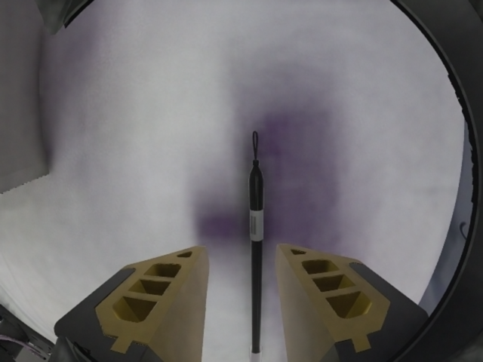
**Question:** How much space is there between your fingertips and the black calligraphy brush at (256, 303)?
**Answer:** 8.5 cm

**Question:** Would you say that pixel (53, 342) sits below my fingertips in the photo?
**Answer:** yes

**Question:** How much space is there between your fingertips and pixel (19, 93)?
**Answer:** 18.0 cm

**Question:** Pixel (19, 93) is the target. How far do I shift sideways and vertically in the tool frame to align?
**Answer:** left 15.3 cm, up 9.0 cm

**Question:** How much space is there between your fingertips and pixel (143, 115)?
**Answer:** 9.8 cm

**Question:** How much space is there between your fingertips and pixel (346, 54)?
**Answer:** 13.9 cm

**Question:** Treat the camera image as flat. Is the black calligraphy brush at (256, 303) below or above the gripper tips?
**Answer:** below

